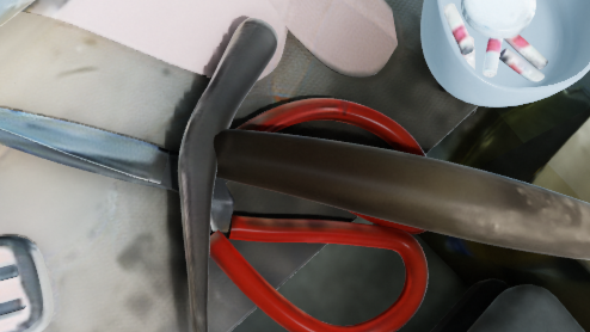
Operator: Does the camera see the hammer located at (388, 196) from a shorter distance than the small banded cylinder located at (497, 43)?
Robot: Yes
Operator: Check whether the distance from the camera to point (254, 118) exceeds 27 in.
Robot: No
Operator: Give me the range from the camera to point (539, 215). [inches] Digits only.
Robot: 10.9
